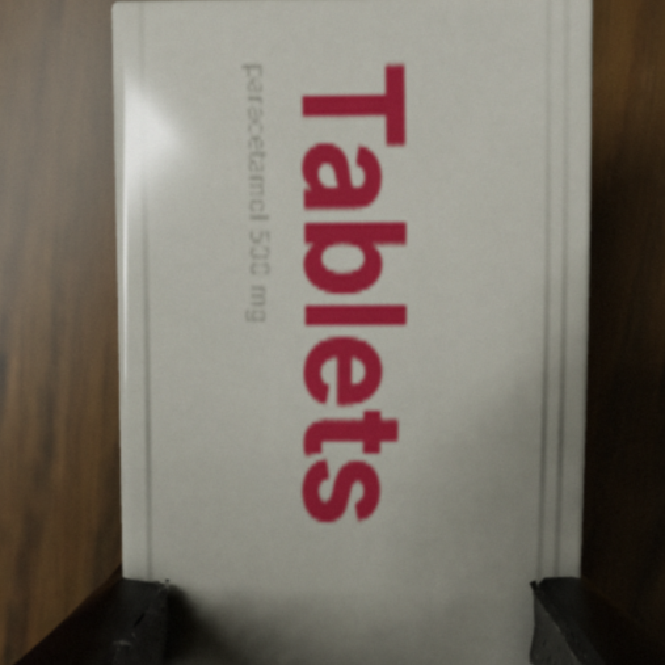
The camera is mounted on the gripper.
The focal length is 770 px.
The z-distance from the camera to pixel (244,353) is 7.8 cm.
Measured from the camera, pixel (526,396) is 7.9 cm away.
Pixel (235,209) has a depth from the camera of 7.8 cm.
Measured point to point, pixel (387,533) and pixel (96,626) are 3.0 cm apart.
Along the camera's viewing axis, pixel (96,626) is 7.0 cm out.
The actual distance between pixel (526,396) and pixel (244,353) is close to 2.9 cm.
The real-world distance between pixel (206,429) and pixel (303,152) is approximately 3.0 cm.
